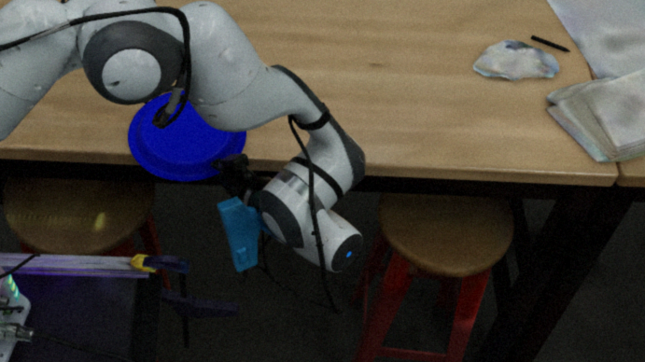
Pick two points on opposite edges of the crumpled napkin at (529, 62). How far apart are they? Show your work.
True size ≈ 16.6 cm
Edges: (479, 54), (558, 68)
Apparent size = sqrt((558 - 479)^2 + (68 - 54)^2) = 80 px
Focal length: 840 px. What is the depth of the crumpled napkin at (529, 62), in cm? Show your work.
Depth = focal length * true size / apparent size = 840 * 16.6 / 80 = 174.3 cm
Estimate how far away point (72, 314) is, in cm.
135.3
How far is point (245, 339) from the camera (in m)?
2.416
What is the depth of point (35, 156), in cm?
157.6
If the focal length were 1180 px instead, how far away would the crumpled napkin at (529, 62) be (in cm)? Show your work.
Depth = focal length * true size / apparent size = 1180 * 16.6 / 80 = 244.8 cm
